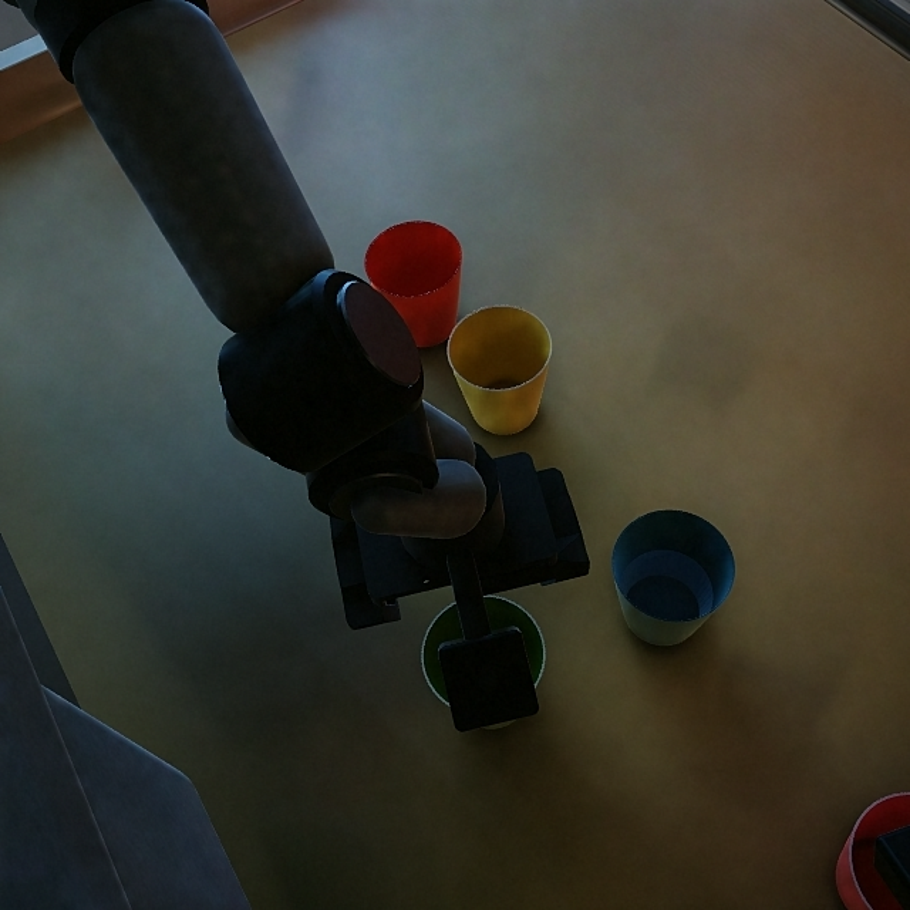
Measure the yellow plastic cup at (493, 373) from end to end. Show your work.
Physical size ≈ 9.9 cm
Opposite edges: (482, 427), (509, 306)
Size in the image = sqrt((509 - 482)^2 + (427 - 306)^2) = 124 px
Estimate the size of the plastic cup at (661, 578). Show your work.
Physical size ≈ 8.5 cm
Opposite edges: (624, 616), (714, 526)
Size in the image = sqrt((714 - 624)^2 + (616 - 526)^2) = 127 px
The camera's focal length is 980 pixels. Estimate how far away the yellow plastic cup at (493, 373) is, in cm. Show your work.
Depth = focal length * physical size / size in the image = 980 * 9.9 / 124 = 78.2 cm
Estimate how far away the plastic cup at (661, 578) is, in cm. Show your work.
Depth = focal length * physical size / size in the image = 980 * 8.5 / 127 = 65.6 cm
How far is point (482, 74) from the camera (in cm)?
100.1
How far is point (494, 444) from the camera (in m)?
0.788
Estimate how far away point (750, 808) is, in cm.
63.8
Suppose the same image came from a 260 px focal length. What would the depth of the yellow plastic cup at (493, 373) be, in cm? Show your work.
Depth = focal length * physical size / size in the image = 260 * 9.9 / 124 = 20.8 cm
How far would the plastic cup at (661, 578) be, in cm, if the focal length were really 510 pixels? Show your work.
Depth = focal length * physical size / size in the image = 510 * 8.5 / 127 = 34.1 cm
